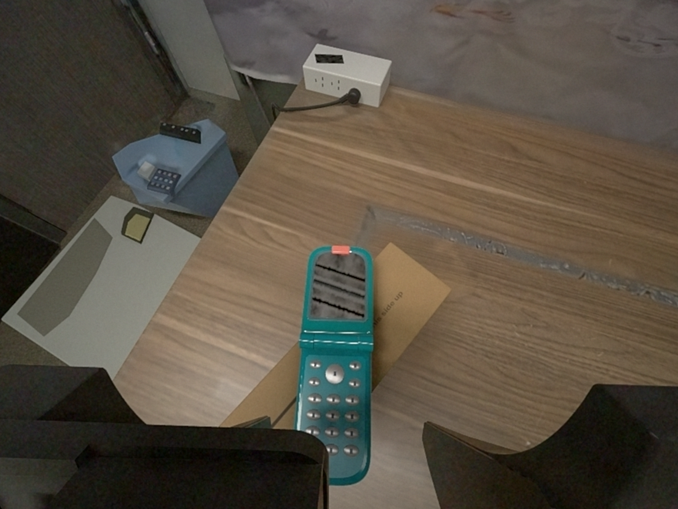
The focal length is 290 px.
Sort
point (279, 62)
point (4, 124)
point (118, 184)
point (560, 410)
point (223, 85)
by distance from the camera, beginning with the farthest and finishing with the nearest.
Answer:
1. point (223, 85)
2. point (118, 184)
3. point (4, 124)
4. point (279, 62)
5. point (560, 410)

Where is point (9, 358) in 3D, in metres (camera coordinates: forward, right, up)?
(1.209, -1.300, -0.411)

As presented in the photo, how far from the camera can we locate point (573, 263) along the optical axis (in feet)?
1.282

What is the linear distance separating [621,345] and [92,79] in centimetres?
194.7

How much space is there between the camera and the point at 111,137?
58.71 inches

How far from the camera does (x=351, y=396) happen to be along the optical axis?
7.52 inches

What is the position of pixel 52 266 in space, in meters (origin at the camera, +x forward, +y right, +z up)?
(1.110, -1.043, -0.046)

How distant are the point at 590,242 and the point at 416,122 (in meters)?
0.321

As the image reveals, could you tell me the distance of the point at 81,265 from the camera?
44.08 inches

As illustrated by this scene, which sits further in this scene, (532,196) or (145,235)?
(145,235)

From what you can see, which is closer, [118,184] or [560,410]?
[560,410]

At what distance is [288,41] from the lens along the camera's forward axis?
1.796 ft

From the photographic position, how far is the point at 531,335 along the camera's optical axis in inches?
13.99

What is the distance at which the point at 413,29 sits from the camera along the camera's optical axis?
46.5 cm

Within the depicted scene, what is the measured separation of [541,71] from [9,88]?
1663 millimetres

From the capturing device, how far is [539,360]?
343mm

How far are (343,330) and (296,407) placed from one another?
5.7 centimetres

